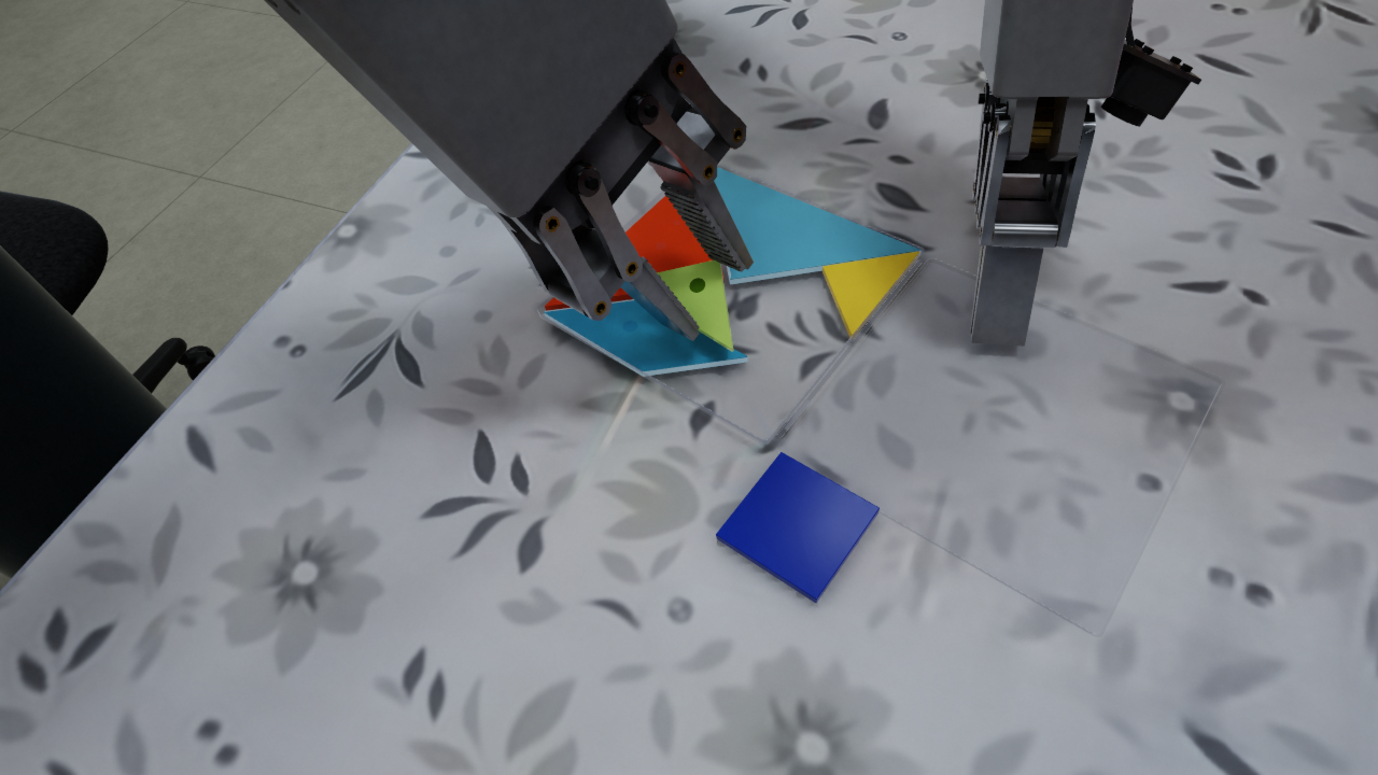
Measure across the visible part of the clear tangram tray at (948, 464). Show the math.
Physical size ≈ 14.6 cm
Edge pixels: (863, 339), (1163, 510)
Apparent size = √((1163 - 863)² + (510 - 339)²) = 345 px
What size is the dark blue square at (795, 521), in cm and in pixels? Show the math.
Physical size ≈ 4.9 cm
Edge pixels: (749, 491), (848, 556)
Apparent size = √((848 - 749)² + (556 - 491)²) = 118 px
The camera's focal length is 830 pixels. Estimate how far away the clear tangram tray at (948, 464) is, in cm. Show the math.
Distance = focal length · physical size / apparent size = 830 · 14.6 / 345 = 35.1 cm
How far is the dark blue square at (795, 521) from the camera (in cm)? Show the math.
Distance = focal length · physical size / apparent size = 830 · 4.9 / 118 = 34.5 cm
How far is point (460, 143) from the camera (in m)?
0.25
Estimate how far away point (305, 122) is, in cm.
187.0
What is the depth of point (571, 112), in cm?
27.6
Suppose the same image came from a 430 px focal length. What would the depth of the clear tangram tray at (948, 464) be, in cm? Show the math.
Distance = focal length · physical size / apparent size = 430 · 14.6 / 345 = 18.2 cm
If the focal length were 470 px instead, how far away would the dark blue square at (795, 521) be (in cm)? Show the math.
Distance = focal length · physical size / apparent size = 470 · 4.9 / 118 = 19.5 cm
